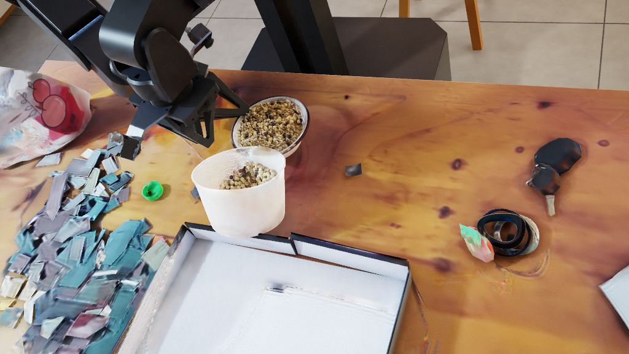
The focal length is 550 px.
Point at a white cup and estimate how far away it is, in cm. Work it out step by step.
Location: (223, 217)
Edge pixels: (198, 192), (284, 192)
Size in pixels = 284 - 198 = 86 px
Real size ≈ 10.7 cm
Depth = focal length × real size / size in pixels = 550 × 10.7 / 86 = 68.4 cm
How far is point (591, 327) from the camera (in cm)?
56.3
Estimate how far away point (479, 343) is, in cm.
58.4
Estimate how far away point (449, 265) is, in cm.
64.2
